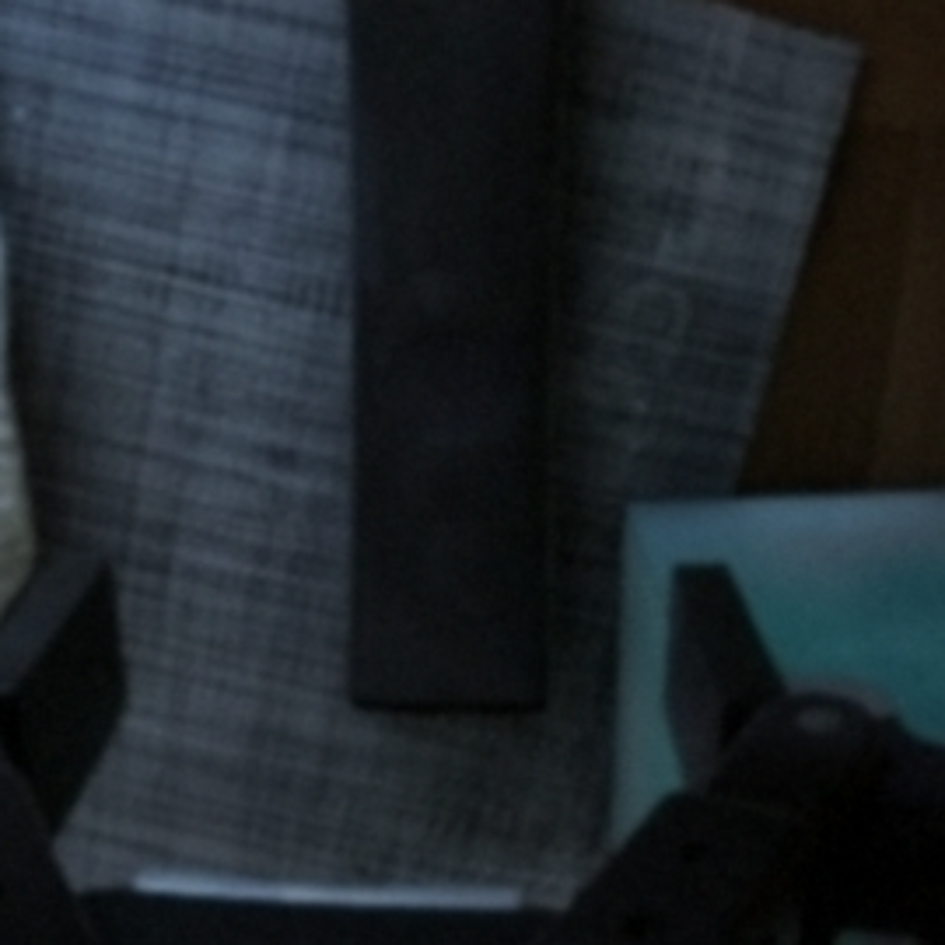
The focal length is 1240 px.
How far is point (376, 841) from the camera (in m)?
0.339
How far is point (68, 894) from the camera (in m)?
0.075
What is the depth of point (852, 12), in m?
0.288
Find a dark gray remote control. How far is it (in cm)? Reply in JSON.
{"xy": [484, 428], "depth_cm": 28.5}
